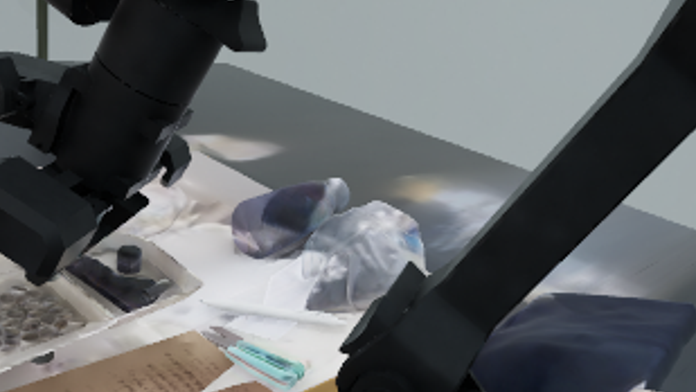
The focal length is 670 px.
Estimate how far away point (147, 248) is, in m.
0.540
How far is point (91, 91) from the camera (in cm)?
35.7
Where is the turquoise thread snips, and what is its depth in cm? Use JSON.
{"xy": [233, 341], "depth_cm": 58.4}
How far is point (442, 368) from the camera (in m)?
0.335
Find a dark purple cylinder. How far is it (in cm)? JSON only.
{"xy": [271, 217], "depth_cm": 72.5}
